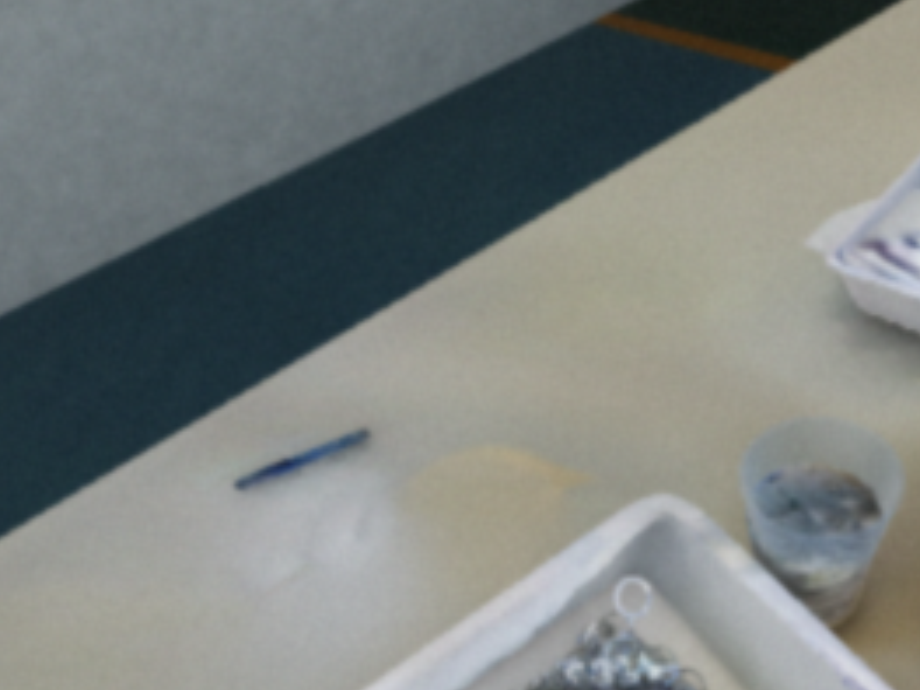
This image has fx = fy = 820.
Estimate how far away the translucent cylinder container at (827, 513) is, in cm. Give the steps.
Real size ≈ 9.2 cm
Edge pixels: (738, 479), (880, 542)
Size in pixels = √((880 - 738)² + (542 - 479)²) = 155 px
Distance from the camera = focal length × real size / size in pixels = 820 × 9.2 / 155 = 48.7 cm
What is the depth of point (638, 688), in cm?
52.3
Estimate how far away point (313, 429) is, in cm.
79.7
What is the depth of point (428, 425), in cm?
77.6
